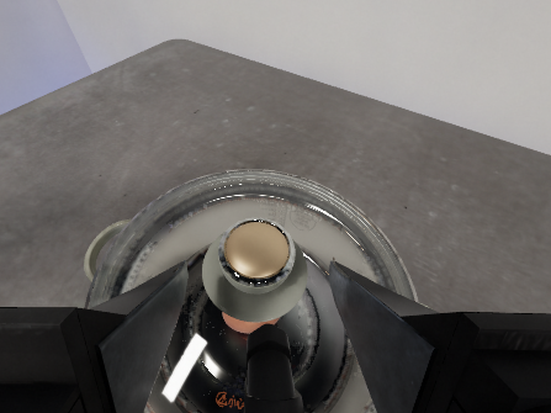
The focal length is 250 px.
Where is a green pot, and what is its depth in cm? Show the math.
Position in the image: (89, 273)
Endpoints: (85, 273), (116, 222)
Span in pixels = √((116 − 85)² + (273 − 222)²) = 60 px
True span ≈ 5.2 cm
Depth = focal length × true span / span in pixels = 250 × 5.2 / 60 = 21.7 cm
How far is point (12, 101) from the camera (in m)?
1.069
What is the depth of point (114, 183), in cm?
43.7
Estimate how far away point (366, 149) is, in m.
0.487
